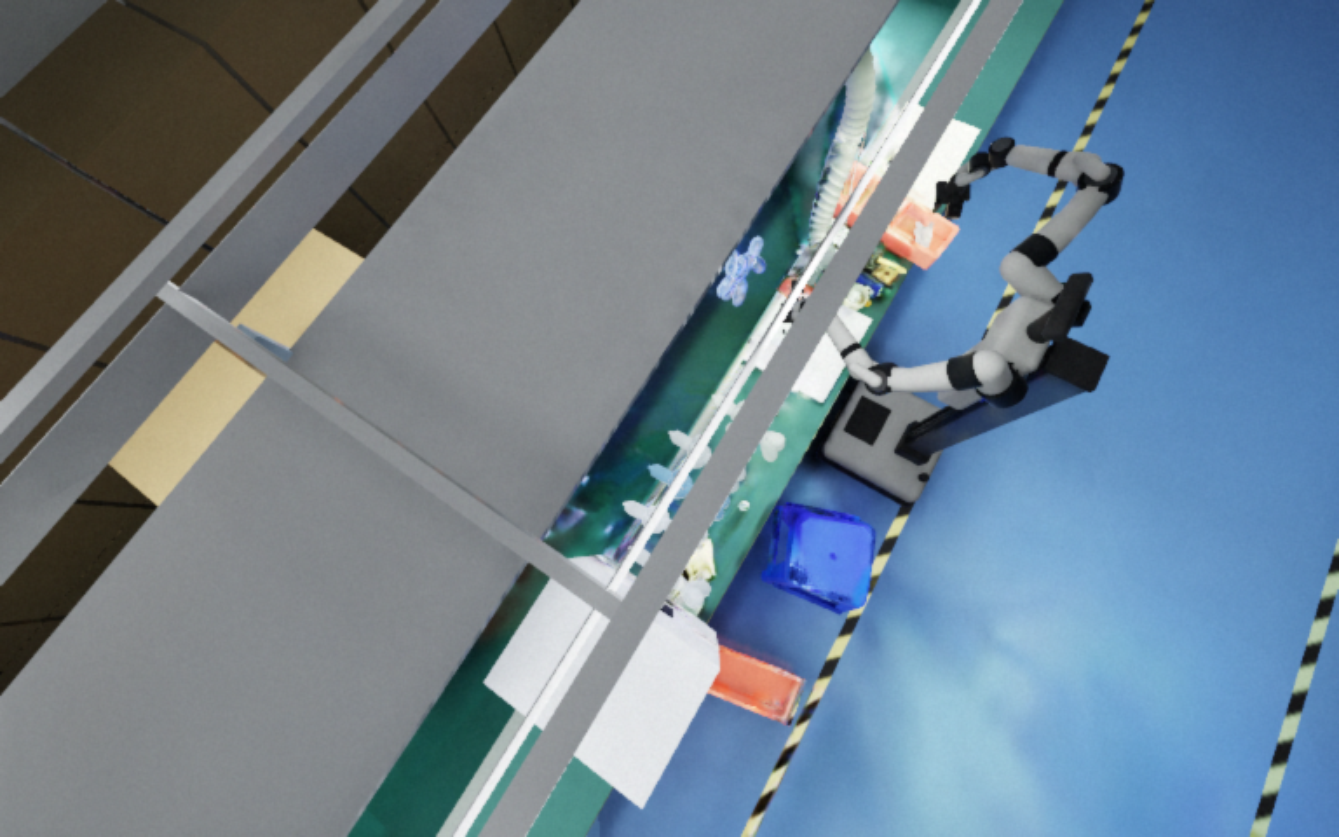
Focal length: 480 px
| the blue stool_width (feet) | 1.5 |
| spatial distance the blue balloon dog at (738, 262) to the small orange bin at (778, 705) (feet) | 6.2 |
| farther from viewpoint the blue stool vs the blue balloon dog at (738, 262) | blue stool |
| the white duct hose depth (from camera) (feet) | 5.3 |
